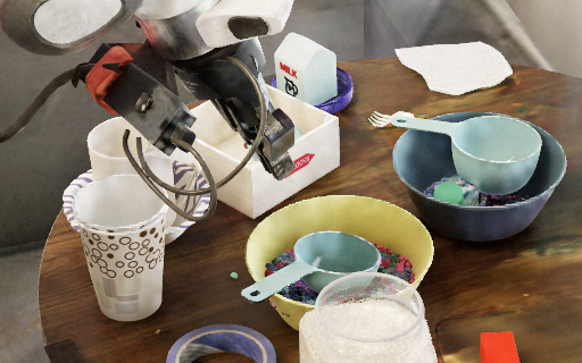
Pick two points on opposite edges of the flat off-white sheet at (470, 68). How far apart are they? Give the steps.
Real span: about 11.1 cm
Endpoints: (417, 71), (510, 66)
Span in pixels = sqrt((510 - 417)^2 + (71 - 66)^2) = 93 px
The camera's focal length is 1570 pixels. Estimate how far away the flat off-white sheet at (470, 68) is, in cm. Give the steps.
Depth = focal length * real span / span in pixels = 1570 * 11.1 / 93 = 187.4 cm
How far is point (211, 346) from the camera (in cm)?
144.8
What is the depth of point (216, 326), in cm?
144.7
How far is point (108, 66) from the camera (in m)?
1.296
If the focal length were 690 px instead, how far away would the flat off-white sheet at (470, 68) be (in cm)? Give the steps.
Depth = focal length * real span / span in pixels = 690 * 11.1 / 93 = 82.4 cm
